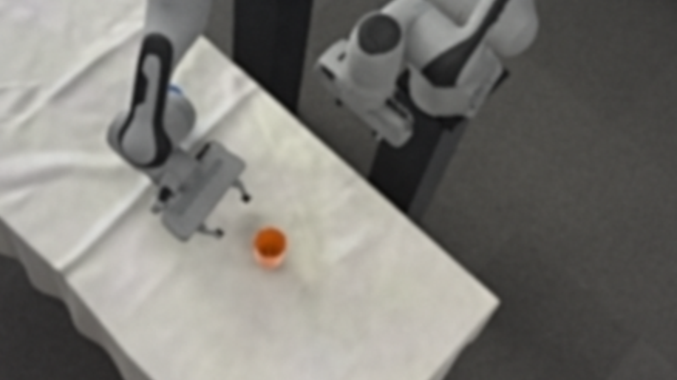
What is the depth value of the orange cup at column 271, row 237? Approximately 1.98 m.
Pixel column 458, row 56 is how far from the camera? The depth is 1.53 m.
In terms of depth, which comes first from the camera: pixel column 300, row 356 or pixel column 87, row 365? Pixel column 300, row 356 is closest.
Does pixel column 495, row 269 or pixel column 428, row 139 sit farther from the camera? Pixel column 495, row 269 is more distant.
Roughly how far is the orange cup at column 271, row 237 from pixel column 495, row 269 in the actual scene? approx 1.04 m
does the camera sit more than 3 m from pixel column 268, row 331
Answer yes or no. no
